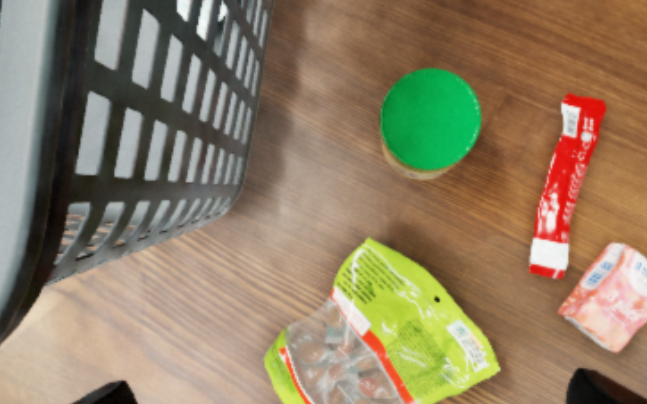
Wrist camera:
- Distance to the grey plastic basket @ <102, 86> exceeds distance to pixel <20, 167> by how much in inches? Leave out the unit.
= 1.8
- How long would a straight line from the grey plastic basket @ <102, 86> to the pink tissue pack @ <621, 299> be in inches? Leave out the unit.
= 14.0
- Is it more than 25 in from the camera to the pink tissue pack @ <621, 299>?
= nope
